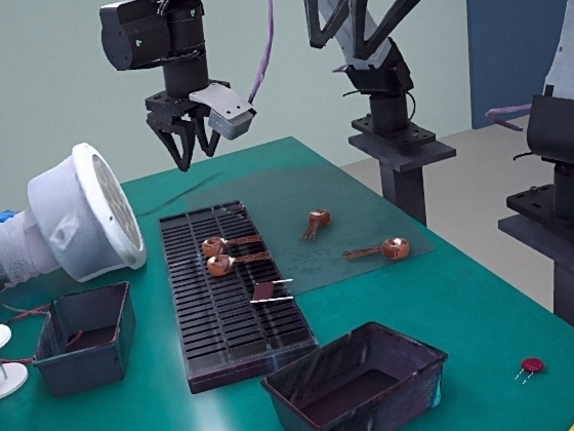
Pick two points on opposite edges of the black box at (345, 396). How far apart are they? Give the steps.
Physical size ≈ 15.1 cm
Edges: (285, 429), (436, 347)
Size in the image = √((436 - 285)² + (429 - 347)²) = 172 px
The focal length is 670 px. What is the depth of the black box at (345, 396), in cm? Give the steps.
Distance from the camera = focal length · physical size / size in the image = 670 · 15.1 / 172 = 58.8 cm
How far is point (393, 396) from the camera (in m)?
0.568
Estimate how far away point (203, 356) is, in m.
0.726
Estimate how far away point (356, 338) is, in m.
0.647
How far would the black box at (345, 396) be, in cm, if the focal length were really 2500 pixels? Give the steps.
Distance from the camera = focal length · physical size / size in the image = 2500 · 15.1 / 172 = 219.5 cm
